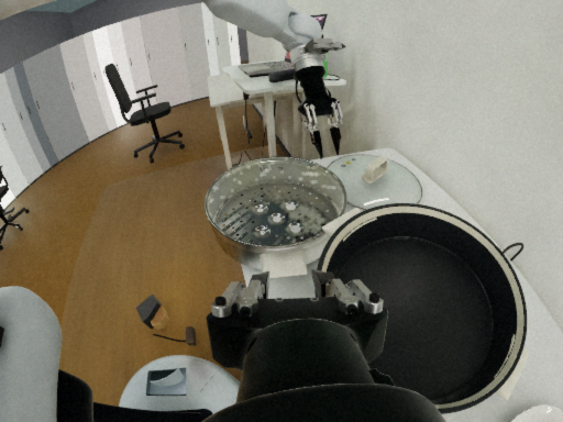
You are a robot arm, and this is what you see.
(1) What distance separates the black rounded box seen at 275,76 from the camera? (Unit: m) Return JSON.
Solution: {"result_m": 0.722}
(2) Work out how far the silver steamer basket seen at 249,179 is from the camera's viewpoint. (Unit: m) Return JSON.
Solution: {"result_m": 0.628}
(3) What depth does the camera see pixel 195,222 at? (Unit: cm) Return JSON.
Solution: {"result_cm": 162.7}
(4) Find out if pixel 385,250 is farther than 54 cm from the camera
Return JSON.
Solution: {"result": false}
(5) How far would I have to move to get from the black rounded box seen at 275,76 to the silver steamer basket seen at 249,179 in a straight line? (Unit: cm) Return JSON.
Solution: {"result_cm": 38.1}
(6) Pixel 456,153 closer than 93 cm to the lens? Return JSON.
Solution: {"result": true}
